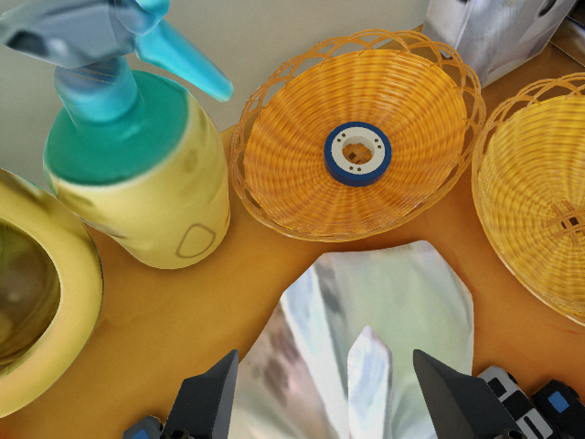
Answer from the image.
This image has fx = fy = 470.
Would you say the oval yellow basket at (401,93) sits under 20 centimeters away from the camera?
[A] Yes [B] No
[B]

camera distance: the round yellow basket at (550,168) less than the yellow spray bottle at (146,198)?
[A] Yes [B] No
[B]

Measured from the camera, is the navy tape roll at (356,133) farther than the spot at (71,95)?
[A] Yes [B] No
[A]

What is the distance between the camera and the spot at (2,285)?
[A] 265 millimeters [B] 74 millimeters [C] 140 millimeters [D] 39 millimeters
[A]

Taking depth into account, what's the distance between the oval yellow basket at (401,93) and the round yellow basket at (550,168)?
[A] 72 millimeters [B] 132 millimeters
[B]

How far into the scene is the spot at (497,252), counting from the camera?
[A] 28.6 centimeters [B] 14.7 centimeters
[A]

